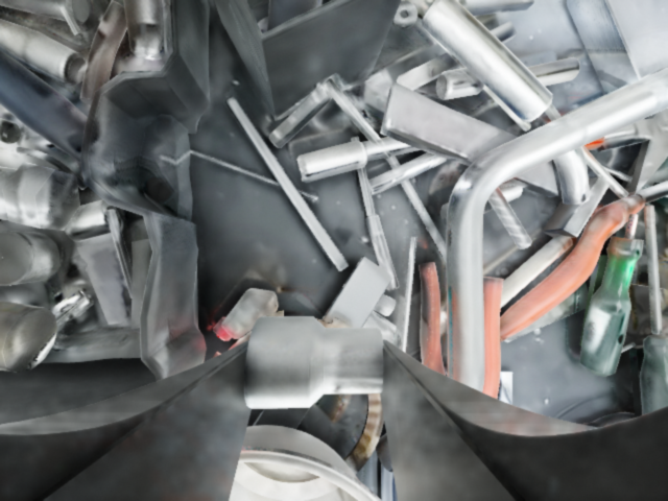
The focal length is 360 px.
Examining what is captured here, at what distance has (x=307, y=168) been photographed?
24.3cm

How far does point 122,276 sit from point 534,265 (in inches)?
10.86

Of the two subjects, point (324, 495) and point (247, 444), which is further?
point (324, 495)

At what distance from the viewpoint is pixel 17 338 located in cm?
16.1

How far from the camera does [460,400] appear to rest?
0.063 m

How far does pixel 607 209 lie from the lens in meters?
0.256

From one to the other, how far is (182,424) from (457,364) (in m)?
0.191

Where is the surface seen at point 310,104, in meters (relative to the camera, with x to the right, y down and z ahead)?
(-0.016, -0.097, 0.241)

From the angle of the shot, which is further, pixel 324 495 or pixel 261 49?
pixel 324 495

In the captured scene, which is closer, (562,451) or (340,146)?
(562,451)

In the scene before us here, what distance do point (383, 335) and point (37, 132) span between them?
0.771ft

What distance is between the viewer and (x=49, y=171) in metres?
0.172

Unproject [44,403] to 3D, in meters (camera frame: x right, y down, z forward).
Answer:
(-0.141, 0.074, 0.175)

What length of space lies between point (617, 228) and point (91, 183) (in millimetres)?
320

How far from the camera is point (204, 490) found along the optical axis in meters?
0.078

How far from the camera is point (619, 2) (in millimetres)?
271

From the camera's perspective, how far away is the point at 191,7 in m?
0.200
